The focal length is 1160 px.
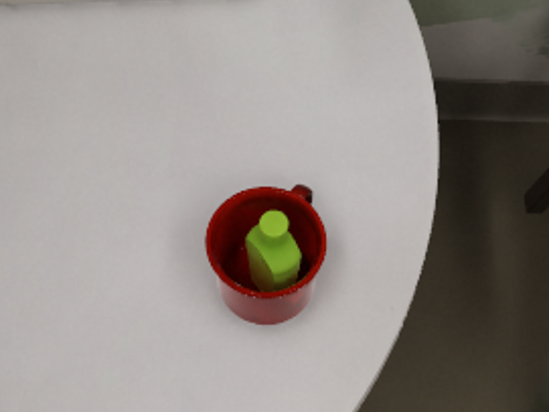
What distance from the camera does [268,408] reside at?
2.983ft

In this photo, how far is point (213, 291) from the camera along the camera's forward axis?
952mm

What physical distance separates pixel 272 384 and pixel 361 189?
0.618 ft

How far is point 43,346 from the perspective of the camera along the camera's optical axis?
0.93 metres

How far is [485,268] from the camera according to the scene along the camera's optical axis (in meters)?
1.77

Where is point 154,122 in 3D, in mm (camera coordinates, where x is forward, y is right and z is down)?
(1022, -105, -73)

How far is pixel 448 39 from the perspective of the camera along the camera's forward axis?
1.70 metres

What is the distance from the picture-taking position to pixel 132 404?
910 mm

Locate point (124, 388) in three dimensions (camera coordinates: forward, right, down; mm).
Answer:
(916, -118, 144)

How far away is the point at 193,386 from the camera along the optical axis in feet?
3.01

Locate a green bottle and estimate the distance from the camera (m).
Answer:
(270, 242), 0.851 m

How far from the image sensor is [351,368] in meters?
0.92
